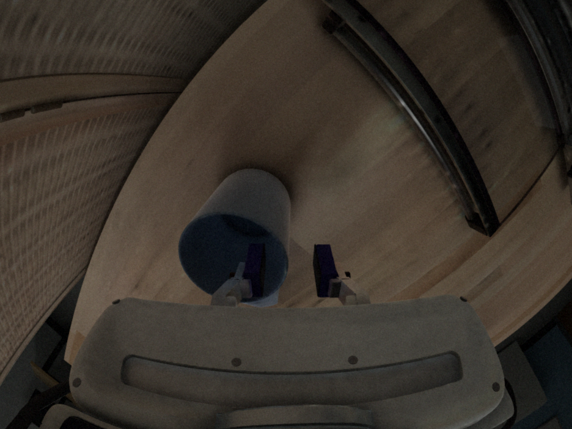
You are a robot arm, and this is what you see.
Of pixel (200, 344) and pixel (267, 205), the camera is farther from pixel (267, 205).
Between pixel (181, 401) and pixel (260, 376), the distance is 1.3 inches.
Pixel (376, 399) lies at roughly 2.8 inches from the camera.
From the viewpoint of this photo, pixel (225, 409) is 2.6 inches away.
Seen from the camera, pixel (217, 256) lies at a depth of 8.6 inches.
Pixel (260, 376) is at a depth of 3.3 inches.
Along the camera's viewing axis, pixel (181, 401) is 2.6 inches out.
